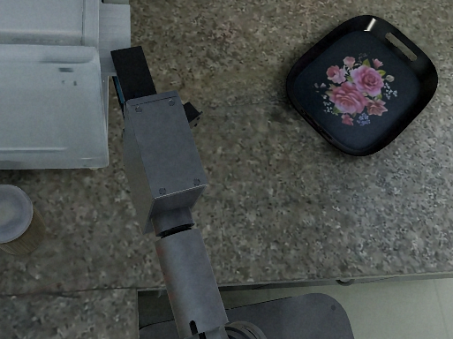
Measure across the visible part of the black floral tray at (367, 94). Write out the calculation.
Physical size ≈ 21.4 cm
Edges: (318, 40), (406, 127)
Apparent size = sqrt((406 - 318)^2 + (127 - 40)^2) = 124 px
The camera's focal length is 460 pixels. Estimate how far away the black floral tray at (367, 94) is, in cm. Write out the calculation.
Depth = focal length * physical size / apparent size = 460 * 21.4 / 124 = 79.4 cm
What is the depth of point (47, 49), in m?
0.401
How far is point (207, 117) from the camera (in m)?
0.771
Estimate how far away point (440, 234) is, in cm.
74.8
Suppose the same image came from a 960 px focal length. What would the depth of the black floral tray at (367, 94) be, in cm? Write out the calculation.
Depth = focal length * physical size / apparent size = 960 * 21.4 / 124 = 165.7 cm
